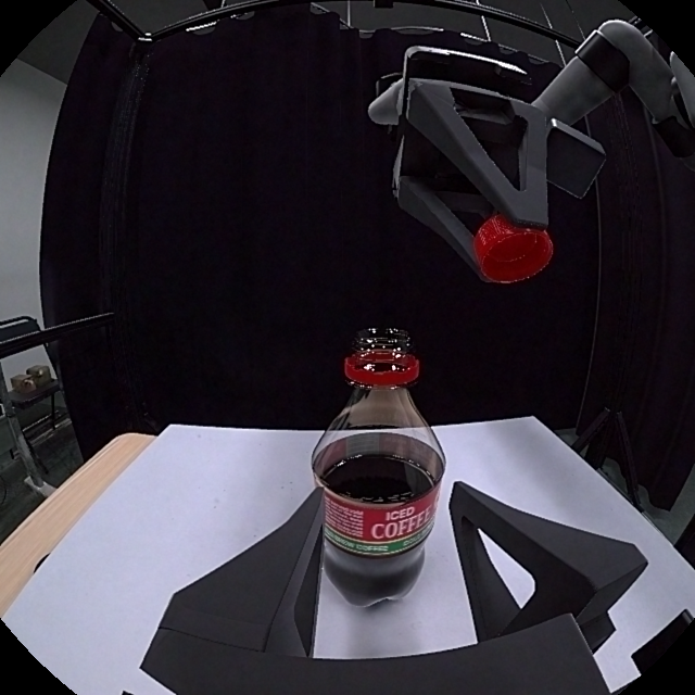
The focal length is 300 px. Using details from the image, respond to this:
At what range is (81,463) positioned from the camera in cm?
110.7

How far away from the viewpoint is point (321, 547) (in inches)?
3.49

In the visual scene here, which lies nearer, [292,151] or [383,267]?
[292,151]

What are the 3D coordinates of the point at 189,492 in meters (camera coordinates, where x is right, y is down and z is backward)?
(-0.145, 0.133, -0.230)

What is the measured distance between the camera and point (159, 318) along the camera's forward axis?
1.078 metres

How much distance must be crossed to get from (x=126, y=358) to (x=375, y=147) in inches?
53.84

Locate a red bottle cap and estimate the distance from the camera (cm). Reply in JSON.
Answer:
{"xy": [498, 244], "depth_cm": 10.5}

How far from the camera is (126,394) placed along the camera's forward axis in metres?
0.976

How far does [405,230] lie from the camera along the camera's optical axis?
46.54 inches

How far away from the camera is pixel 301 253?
99.2 centimetres

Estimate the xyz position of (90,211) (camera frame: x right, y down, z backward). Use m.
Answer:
(-0.997, -0.529, -0.794)

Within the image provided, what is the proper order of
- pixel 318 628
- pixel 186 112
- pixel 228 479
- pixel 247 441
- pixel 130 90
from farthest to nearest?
1. pixel 186 112
2. pixel 130 90
3. pixel 247 441
4. pixel 228 479
5. pixel 318 628

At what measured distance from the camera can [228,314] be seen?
107.2 centimetres

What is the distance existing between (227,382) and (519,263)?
1.186 meters

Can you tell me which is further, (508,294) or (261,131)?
(508,294)

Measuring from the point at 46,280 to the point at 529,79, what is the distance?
4.162 ft

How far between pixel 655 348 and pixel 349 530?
4.788ft

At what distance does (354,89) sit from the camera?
39.44 inches
